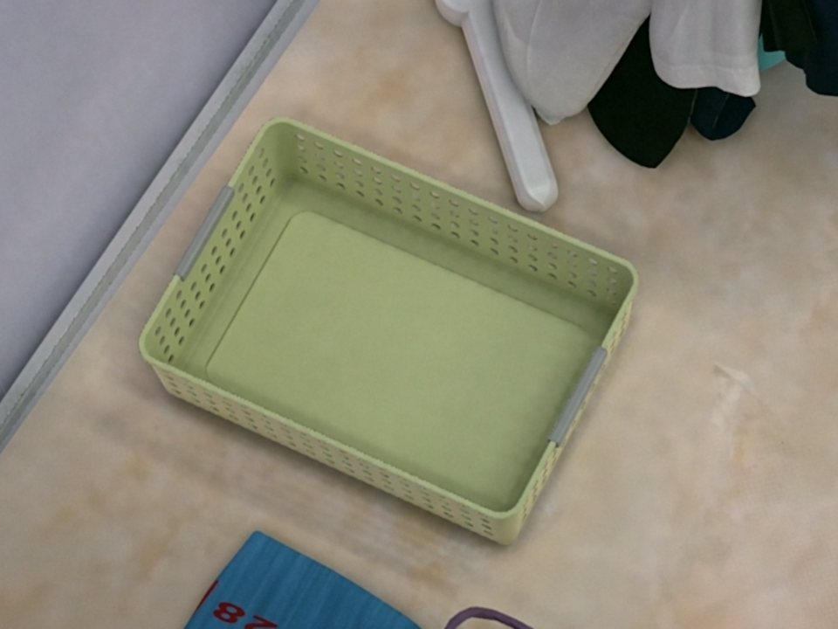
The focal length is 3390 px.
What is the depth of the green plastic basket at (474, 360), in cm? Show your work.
Real span ≈ 30.8 cm
Opposite edges: (194, 234), (583, 410)
Span in the image = √((583 − 194)² + (410 − 234)²) = 427 px
Distance from the camera = focal length × real span / span in the image = 3390 × 30.8 / 427 = 244.5 cm
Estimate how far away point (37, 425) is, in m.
2.452
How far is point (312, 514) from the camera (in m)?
2.400
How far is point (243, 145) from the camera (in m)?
2.529
